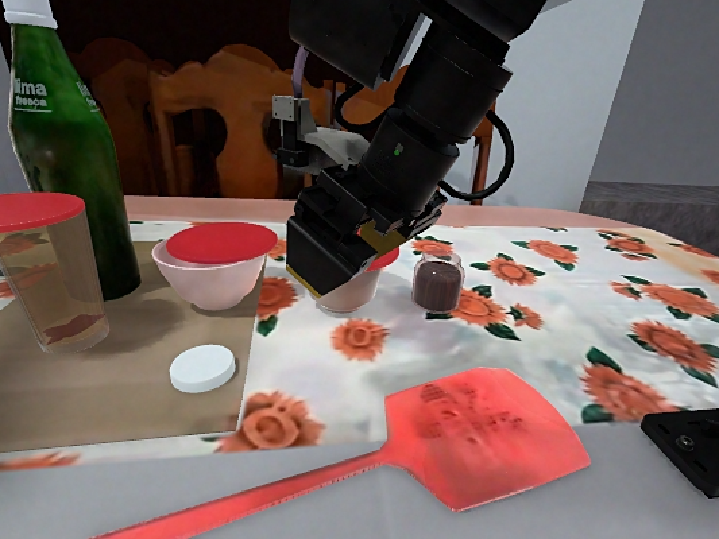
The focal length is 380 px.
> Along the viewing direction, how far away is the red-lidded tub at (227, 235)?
48.7 cm
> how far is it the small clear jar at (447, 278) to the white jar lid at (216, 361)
27.4 cm
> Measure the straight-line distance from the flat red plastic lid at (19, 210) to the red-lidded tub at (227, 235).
19.2 cm
